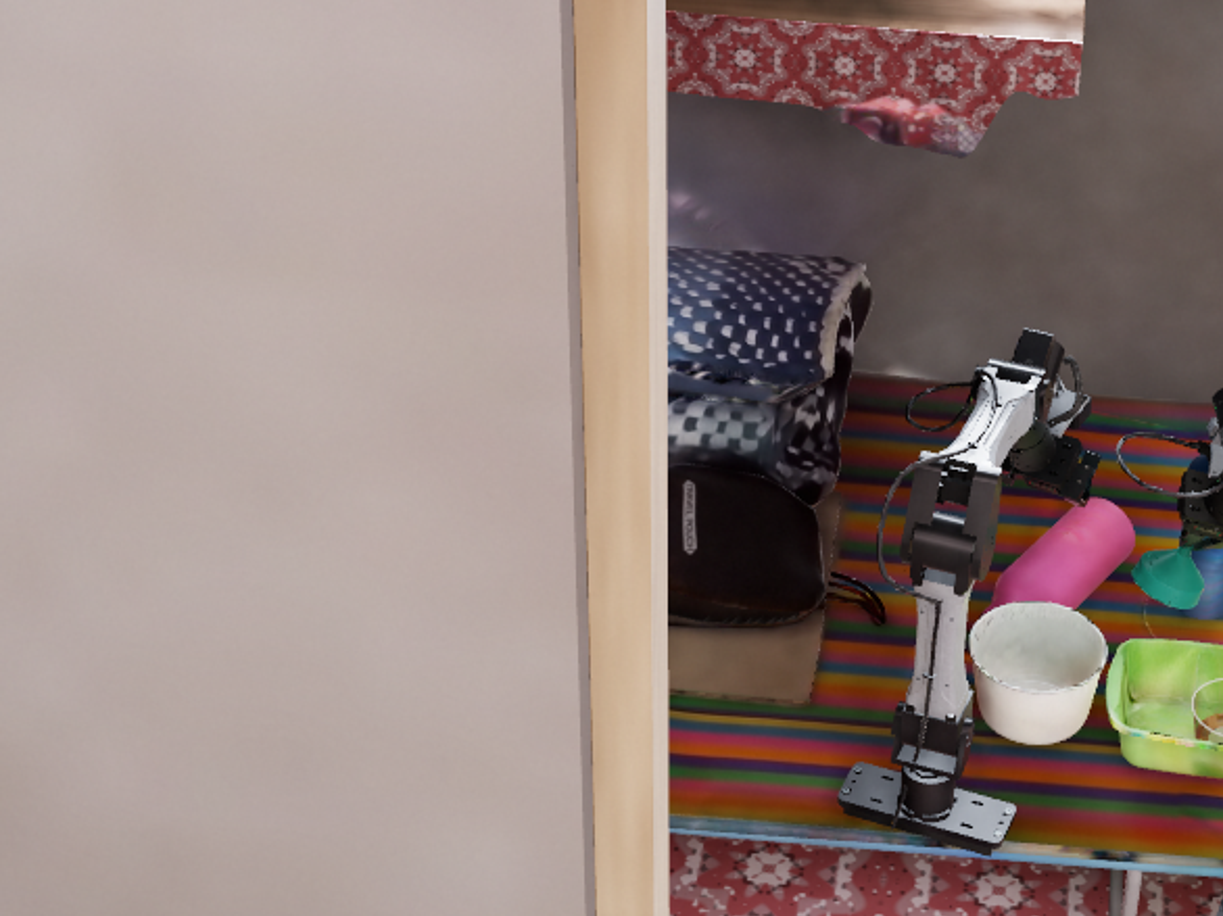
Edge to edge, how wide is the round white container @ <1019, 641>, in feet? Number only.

0.5

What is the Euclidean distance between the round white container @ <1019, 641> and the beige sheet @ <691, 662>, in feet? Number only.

1.3

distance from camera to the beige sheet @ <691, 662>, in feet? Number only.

11.6

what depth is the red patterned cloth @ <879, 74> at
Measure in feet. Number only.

11.3

